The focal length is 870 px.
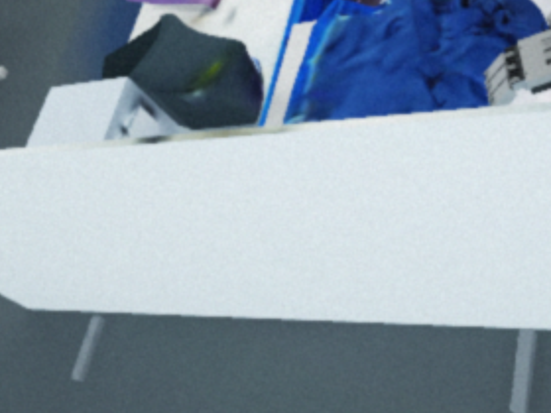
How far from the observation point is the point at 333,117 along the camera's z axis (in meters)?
1.891

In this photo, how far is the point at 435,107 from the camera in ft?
5.723

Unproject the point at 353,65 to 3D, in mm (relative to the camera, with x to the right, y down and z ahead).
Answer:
(178, -316, 1946)

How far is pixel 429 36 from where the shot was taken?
6.162 feet

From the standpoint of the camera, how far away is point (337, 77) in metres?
1.951

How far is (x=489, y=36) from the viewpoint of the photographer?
180.1 cm

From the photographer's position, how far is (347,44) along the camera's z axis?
198.5cm

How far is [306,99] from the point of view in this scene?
194.5 centimetres

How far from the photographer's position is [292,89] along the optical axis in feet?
6.524

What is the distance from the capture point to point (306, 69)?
199.8cm
